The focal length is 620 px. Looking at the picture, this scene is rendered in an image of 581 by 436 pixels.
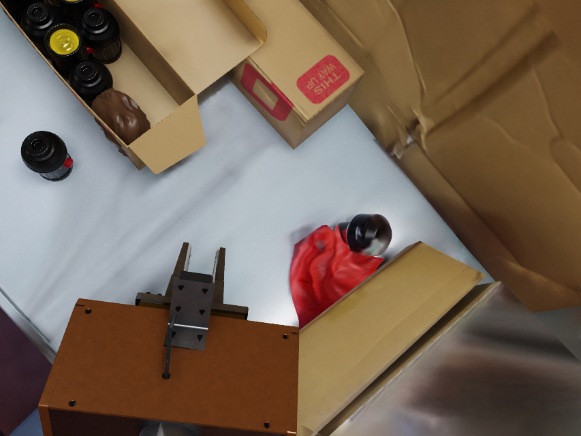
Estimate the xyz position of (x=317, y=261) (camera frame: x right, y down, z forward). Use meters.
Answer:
(0.027, 0.043, 0.615)

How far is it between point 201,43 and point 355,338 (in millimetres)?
304

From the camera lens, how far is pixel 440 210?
661mm

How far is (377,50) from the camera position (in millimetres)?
588

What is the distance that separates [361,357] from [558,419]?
164 mm

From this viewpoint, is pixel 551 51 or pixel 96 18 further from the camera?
pixel 96 18

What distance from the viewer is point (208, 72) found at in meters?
0.571

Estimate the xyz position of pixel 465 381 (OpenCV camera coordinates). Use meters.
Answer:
(0.138, 0.129, 0.482)

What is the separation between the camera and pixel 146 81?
0.652 m

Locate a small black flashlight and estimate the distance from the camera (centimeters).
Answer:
(45,158), 56.4 centimeters

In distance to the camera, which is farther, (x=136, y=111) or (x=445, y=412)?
(x=136, y=111)

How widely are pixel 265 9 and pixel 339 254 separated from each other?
0.249 m

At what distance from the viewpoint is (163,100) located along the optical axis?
0.650m

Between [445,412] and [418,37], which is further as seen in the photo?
[418,37]

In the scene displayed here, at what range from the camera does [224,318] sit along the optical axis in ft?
1.428

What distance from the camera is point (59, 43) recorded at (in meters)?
0.593

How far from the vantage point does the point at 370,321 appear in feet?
1.682

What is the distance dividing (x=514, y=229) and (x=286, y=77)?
260mm
